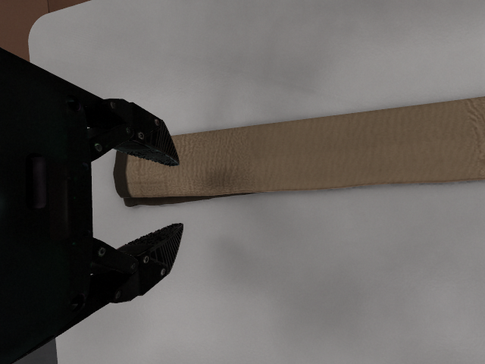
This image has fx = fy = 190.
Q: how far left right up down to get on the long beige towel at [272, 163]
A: right by 3.9 inches, up by 1.4 inches
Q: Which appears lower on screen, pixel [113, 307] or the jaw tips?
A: pixel [113, 307]
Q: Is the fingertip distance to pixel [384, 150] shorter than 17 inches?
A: yes
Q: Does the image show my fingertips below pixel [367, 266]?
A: no
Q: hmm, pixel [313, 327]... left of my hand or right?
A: right
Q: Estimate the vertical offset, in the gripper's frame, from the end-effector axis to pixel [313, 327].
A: down by 6.2 inches
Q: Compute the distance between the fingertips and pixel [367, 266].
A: 8.9 inches
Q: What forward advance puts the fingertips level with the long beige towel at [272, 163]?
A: 1.1 inches
